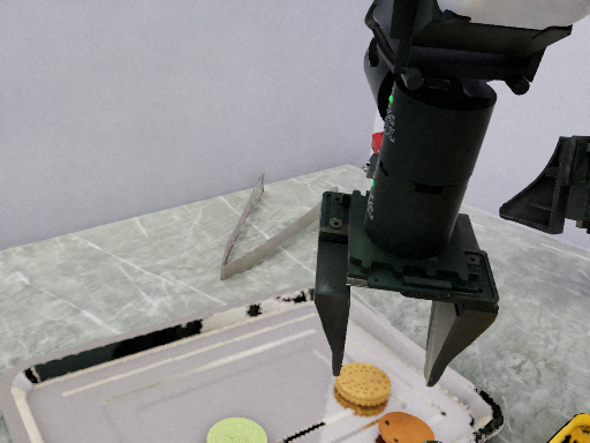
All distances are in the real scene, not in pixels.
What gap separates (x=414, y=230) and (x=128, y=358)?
0.969ft

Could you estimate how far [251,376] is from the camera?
0.50 m

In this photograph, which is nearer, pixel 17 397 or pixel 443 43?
pixel 443 43

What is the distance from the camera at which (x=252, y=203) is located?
2.800 ft

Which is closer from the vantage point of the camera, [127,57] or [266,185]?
[127,57]

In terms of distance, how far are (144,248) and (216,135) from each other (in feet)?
0.73

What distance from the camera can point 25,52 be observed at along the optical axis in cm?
61.7

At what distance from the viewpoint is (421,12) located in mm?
269

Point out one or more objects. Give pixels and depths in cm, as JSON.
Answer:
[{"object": "golden round cookie", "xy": [355, 389], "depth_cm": 48.7}]

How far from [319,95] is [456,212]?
0.67m

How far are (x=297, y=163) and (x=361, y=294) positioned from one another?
0.40 metres

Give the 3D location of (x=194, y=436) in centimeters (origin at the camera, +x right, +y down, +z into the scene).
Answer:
(-7.6, 16.1, 43.3)

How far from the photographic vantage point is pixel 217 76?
81.3 cm

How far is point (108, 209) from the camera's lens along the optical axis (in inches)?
29.65

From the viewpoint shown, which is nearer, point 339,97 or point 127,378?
point 127,378

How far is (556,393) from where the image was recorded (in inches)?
20.92

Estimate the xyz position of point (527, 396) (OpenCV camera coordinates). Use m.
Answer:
(0.210, 0.158, 0.524)

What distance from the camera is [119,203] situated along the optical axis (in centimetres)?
76.2
